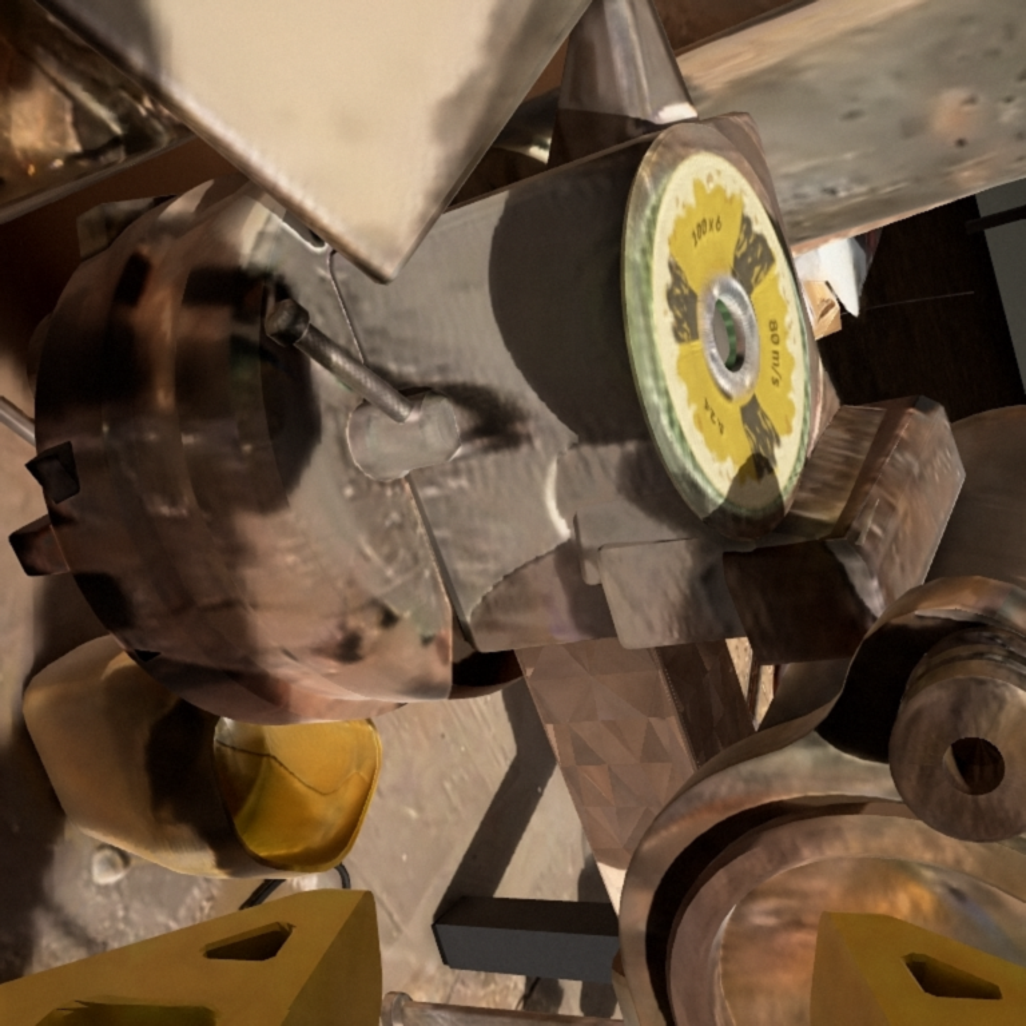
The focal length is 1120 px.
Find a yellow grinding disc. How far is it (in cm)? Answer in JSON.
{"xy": [690, 205], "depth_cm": 21.9}
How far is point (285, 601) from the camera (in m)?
0.277
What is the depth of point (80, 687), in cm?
61.1
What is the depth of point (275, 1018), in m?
0.071
